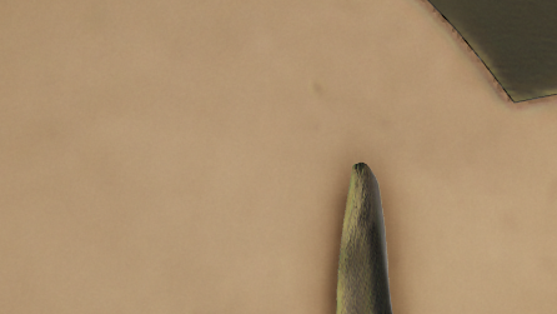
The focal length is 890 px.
**From this vantage point, how far off is the spot at (x=501, y=289)?**
243 millimetres or so.

**Find the depth of the spot at (x=201, y=35).**
273 millimetres.

**How far is the spot at (x=409, y=145) from me, looking through this camera?**
It's 257 millimetres away.

**The spot at (x=531, y=13) is how far from the camera?**
About 265 millimetres from the camera.

**Give the depth of the spot at (x=515, y=268) relative to the camera.**
It's roughly 245 millimetres from the lens.

**Tell me if the spot at (x=222, y=35) is nearer to the camera than 370 millimetres. Answer yes or no.**
yes

